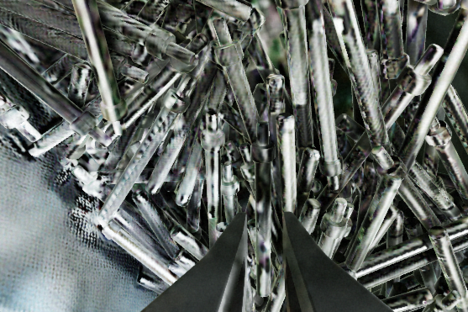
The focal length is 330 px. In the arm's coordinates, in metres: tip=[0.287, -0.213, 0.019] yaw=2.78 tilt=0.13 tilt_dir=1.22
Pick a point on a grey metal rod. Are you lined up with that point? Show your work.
Grey metal rod: at (165, 43)
Going straight down, the gripper lands at: (264, 209)
Offset right in the image: about -0.028 m
Offset up in the image: about 0.059 m
Image right, in the arm's axes = (cos(yaw), sin(yaw)) = (cos(2.78), sin(2.78)) = (-0.935, 0.354)
Image up, in the arm's axes = (-sin(yaw), cos(yaw)) = (-0.354, -0.935)
Move = offset right * image right + offset up * image up = -0.028 * (-0.935, 0.354) + 0.059 * (-0.354, -0.935) = (0.005, -0.065) m
Goal = tip + move = (0.287, -0.213) + (0.005, -0.065) = (0.292, -0.278) m
Distance to move = sqrt(0.005^2 + (-0.065)^2) = 0.065 m
Lined up (within 0.02 m)? 0.065 >= 0.02, so no
